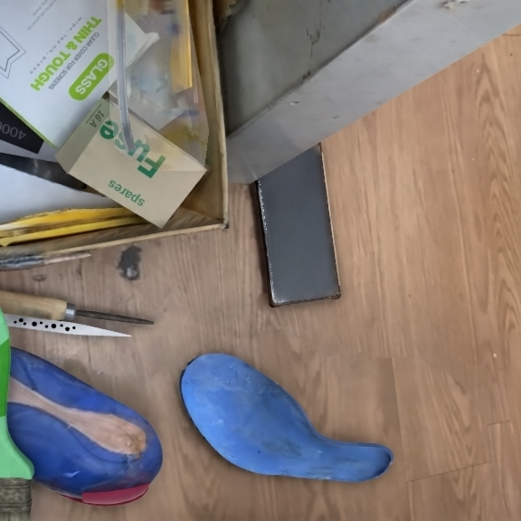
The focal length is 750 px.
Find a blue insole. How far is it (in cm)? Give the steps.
Pixel: (260, 420)
Edges: (254, 472), (296, 401)
Apparent span = √((296 - 254)² + (472 - 401)²) = 82 px
True span ≈ 8.2 cm
Distance from the camera = focal length · true span / apparent span = 750 · 8.2 / 82 = 75.0 cm
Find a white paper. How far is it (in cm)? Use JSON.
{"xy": [21, 205], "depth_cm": 55.9}
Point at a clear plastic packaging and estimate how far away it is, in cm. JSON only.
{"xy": [157, 83], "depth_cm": 49.4}
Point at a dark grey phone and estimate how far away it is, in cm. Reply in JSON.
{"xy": [307, 269], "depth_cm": 78.7}
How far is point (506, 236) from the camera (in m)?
0.905
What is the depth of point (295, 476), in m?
0.760
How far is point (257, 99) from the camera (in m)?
0.520
